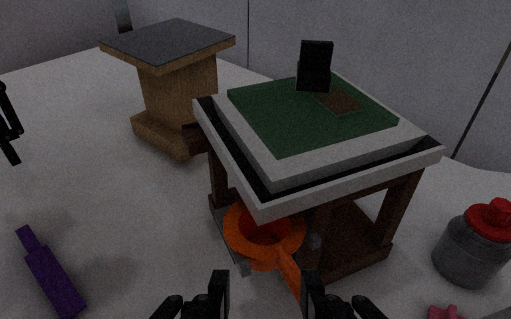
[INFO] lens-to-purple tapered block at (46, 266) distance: 28.7 centimeters
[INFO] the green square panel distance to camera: 24.7 centimeters
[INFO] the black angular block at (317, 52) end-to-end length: 4.1 centimeters
